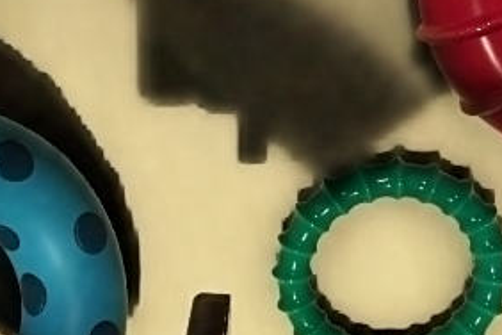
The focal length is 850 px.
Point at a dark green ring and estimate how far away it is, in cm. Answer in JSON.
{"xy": [323, 209], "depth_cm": 21.7}
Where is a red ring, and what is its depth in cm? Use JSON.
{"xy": [481, 6], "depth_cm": 18.4}
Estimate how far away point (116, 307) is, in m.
0.212
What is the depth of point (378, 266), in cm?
23.3
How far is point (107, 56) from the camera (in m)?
0.217
